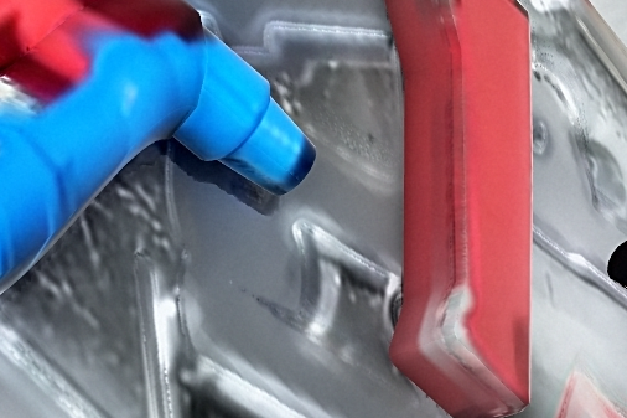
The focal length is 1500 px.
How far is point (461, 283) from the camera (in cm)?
32.9
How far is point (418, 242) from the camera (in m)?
0.35
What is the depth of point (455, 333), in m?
0.32
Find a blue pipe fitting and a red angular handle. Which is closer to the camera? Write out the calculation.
Blue pipe fitting: pixel (27, 72), depth ≈ 26.2 cm
Red angular handle: pixel (438, 341), depth ≈ 32.1 cm
Depths: 26.2 < 32.1
Closer: blue pipe fitting
